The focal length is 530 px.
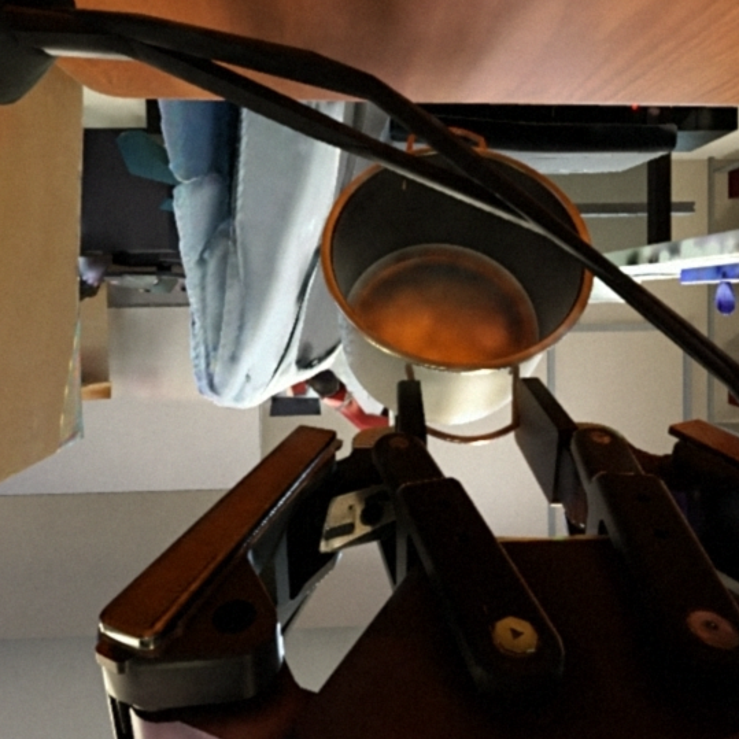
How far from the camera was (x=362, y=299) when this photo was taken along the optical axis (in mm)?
250

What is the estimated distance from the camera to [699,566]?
81 mm

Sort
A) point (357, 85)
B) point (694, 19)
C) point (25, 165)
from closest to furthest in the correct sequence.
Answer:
point (357, 85), point (694, 19), point (25, 165)

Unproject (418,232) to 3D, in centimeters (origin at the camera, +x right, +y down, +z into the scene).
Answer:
(2.4, -6.6, 24.7)

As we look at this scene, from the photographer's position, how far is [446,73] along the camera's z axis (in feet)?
0.715

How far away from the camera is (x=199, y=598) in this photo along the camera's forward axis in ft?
0.270

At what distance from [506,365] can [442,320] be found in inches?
3.33

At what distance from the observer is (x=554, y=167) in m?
0.499

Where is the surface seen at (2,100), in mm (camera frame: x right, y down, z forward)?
(-48, -35, 66)

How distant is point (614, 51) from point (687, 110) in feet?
4.718

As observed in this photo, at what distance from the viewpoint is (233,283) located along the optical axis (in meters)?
0.585

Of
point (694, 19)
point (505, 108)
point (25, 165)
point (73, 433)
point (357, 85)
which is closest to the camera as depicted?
point (357, 85)

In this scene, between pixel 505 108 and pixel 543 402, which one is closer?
pixel 543 402

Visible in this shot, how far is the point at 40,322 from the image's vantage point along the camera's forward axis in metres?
0.238

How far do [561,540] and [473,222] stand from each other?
0.171m

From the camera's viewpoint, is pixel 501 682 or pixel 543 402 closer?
pixel 501 682

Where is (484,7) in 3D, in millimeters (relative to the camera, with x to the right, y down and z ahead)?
(39, -123, 165)

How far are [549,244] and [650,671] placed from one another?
0.166 m

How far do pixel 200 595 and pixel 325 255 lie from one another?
0.123m

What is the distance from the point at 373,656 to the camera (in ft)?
0.253

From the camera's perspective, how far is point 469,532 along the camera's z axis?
8.9 centimetres

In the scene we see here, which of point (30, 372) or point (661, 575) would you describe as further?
point (30, 372)

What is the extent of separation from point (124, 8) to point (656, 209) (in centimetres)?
132.2
